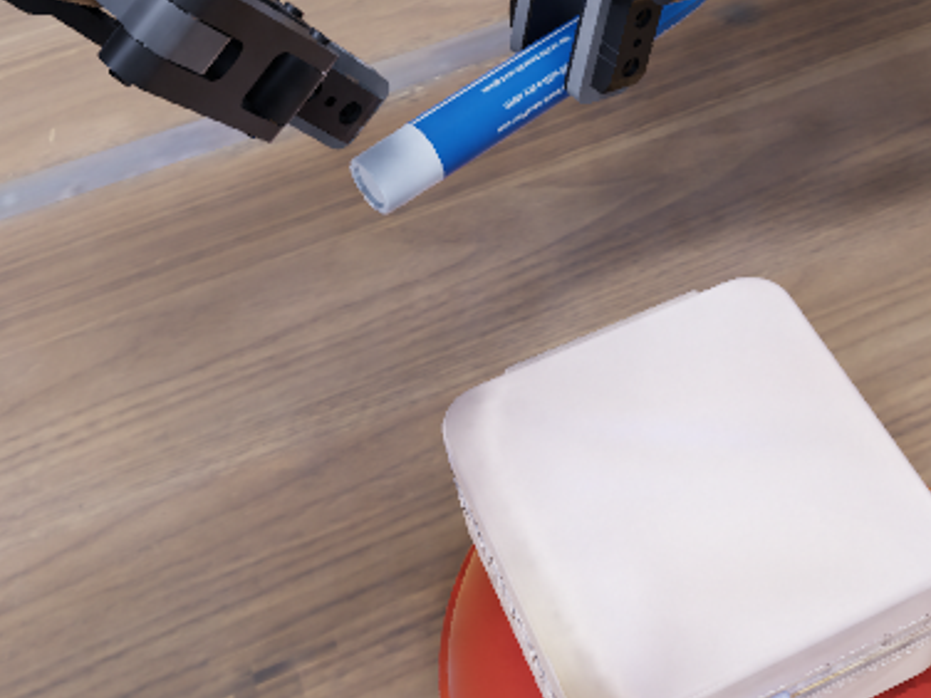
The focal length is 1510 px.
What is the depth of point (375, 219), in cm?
56.6
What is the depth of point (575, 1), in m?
0.443
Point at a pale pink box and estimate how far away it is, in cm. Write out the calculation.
Position in the image: (746, 612)
Opposite edges: (507, 621), (897, 445)
Span in pixels = sqrt((897 - 507)^2 + (621 - 445)^2) = 428 px
Physical span ≈ 10.1 cm
Depth = focal length * physical span / span in pixels = 1510 * 10.1 / 428 = 35.6 cm
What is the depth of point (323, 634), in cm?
45.2
